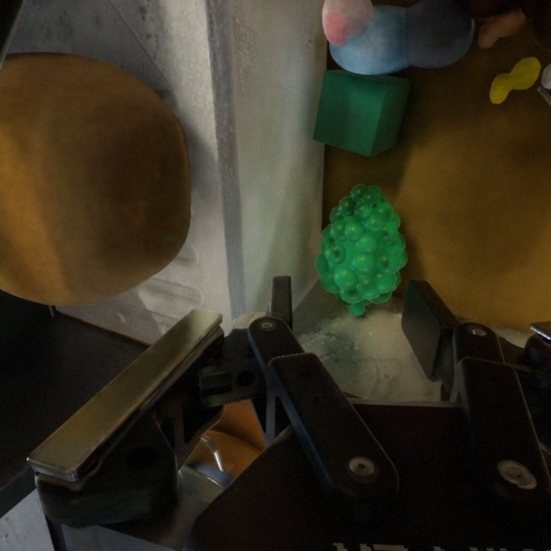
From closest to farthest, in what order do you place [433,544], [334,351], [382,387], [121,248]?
[433,544] < [121,248] < [382,387] < [334,351]

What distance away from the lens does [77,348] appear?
0.662 feet

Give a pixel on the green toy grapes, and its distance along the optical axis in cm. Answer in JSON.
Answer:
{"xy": [348, 266], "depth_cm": 19.8}

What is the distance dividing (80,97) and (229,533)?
0.098 metres

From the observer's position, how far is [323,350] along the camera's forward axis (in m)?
0.198

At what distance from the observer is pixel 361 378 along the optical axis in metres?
0.181

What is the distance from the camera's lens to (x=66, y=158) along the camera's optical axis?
0.097m

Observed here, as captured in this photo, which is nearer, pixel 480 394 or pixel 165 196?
pixel 480 394

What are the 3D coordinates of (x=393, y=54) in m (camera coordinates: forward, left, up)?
(0.150, -0.042, 0.078)

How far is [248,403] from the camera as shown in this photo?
0.184 m

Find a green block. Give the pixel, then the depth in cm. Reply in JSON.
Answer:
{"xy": [376, 100], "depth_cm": 17.1}

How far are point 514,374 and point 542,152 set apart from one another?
0.380ft

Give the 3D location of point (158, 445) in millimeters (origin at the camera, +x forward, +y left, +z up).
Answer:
(79, 22, -32)

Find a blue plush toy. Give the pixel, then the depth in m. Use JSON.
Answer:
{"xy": [414, 33], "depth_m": 0.145}

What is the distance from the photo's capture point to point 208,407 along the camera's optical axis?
4.72 inches

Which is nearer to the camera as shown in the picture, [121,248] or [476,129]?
[121,248]

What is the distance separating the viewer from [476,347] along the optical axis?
0.115 meters

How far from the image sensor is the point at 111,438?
0.258 feet

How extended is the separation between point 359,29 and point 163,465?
14.7 cm

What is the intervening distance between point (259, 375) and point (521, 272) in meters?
0.142
